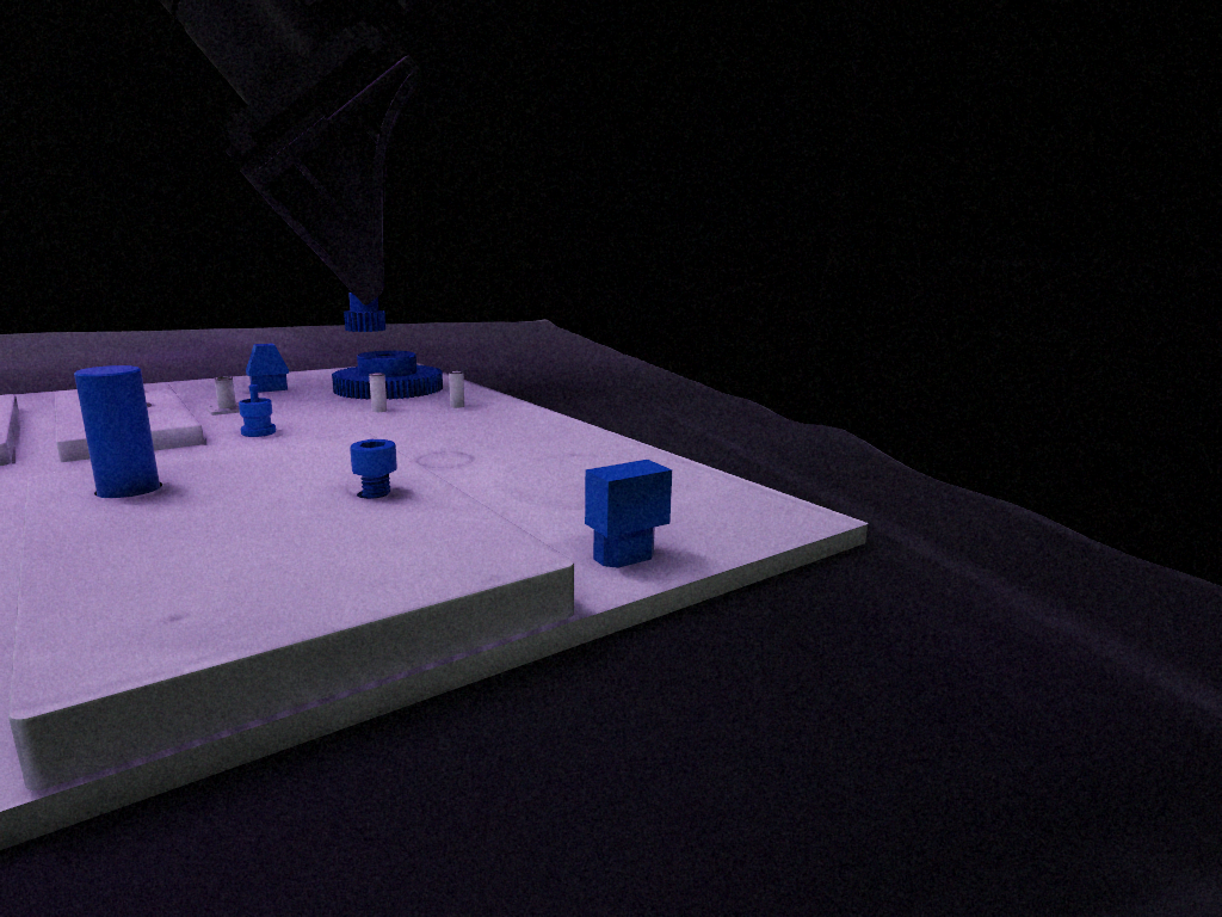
Prompt: How far is the blue peg at (115, 449) from the large blue round gear at (399, 385)? Answer in millimetres.
Response: Around 206 mm, point to point.

Prompt: How long is the blue peg at (115, 449) from one end to the other? Answer in millimetres.
Response: around 37 mm

